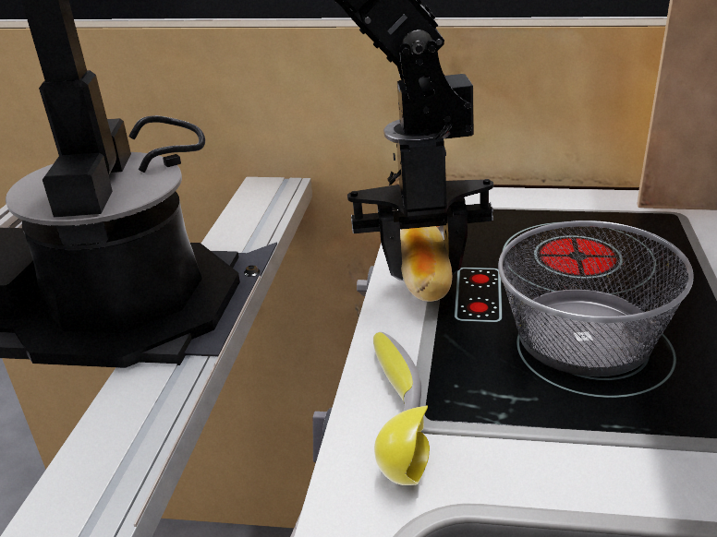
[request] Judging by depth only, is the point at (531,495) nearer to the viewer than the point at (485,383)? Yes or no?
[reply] Yes
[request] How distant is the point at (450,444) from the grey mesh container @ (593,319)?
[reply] 0.107 m
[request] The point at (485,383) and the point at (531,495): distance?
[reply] 0.090 m
